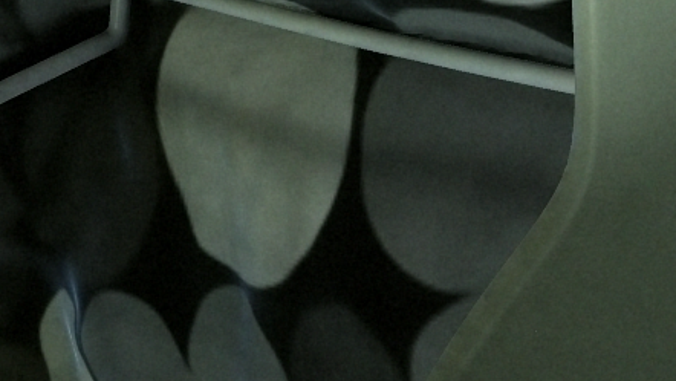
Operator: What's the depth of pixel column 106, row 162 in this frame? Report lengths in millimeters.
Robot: About 512 mm
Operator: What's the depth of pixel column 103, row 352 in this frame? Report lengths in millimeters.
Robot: About 527 mm
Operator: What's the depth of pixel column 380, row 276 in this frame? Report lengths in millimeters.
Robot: About 419 mm
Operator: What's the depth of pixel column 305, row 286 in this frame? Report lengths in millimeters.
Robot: About 442 mm
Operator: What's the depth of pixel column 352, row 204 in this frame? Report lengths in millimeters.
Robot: About 425 mm
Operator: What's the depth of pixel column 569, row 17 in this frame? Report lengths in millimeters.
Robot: About 360 mm
